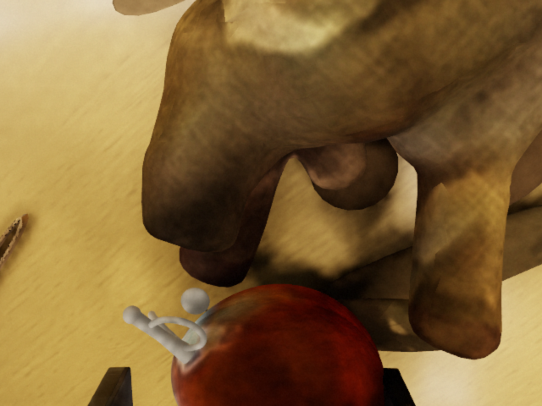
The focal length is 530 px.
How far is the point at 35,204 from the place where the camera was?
0.711 feet

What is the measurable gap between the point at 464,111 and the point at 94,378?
7.49 inches

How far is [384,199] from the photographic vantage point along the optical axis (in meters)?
0.214

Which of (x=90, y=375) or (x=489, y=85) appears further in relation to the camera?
(x=90, y=375)

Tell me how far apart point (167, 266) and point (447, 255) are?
0.119 meters

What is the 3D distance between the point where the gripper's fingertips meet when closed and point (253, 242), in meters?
0.048

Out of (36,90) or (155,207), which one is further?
(36,90)

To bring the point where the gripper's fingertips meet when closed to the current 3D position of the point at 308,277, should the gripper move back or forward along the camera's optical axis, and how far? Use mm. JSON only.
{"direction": "forward", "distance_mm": 24}

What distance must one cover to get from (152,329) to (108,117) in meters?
0.089

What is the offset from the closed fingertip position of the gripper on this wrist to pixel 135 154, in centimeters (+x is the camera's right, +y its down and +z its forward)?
(-4.8, -8.2, 1.2)

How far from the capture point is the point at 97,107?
0.207m

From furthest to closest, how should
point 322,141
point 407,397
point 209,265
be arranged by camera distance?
point 209,265 → point 407,397 → point 322,141

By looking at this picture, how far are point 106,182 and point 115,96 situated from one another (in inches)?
1.36

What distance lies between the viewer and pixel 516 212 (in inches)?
7.75

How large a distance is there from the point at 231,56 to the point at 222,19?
0.011 metres

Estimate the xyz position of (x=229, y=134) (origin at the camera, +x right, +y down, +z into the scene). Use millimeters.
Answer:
(-11, -18, 143)

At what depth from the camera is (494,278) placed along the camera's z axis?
14.8cm

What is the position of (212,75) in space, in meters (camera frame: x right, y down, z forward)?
(-0.015, -0.033, 0.139)

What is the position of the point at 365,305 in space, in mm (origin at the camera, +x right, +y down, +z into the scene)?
(33, 37, 190)

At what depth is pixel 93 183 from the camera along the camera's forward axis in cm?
21.4

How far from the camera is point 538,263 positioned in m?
0.201

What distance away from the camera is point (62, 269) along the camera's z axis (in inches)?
8.80

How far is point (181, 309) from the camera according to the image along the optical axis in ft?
0.745

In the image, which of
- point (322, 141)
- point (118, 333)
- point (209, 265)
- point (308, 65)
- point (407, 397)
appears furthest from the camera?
point (118, 333)

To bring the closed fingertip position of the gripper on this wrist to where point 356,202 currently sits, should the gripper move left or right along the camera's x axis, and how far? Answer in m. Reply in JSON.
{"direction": "right", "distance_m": 0.038}

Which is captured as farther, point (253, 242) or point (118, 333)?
point (118, 333)

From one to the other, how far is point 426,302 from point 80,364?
0.159 m
